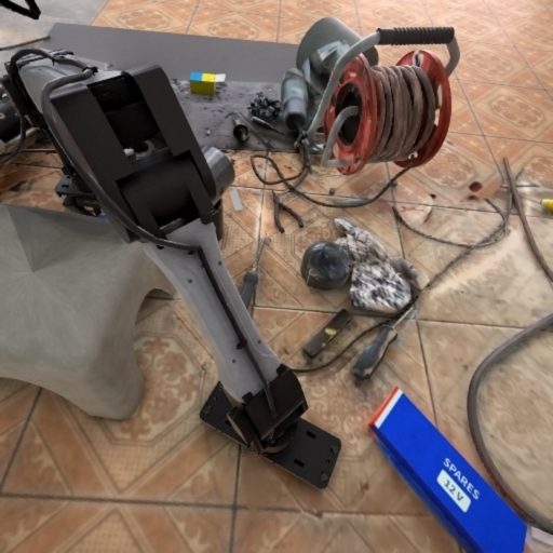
**Question:** If I'm looking through this camera, how far away is the red cable reel at (380, 124)?
**Answer:** Approx. 662 millimetres

**Question:** Of the blue carton at (459, 501) and the mottled rag at (374, 264), which lies nearer to the camera?
**Answer:** The blue carton

**Question:** How far away does the grey hose at (500, 352) sit from the point where this was shot?
**Answer:** Approx. 613 millimetres

**Question:** Is it pixel (97, 78) or pixel (338, 124) that's closer to the camera?
**Answer:** Pixel (97, 78)

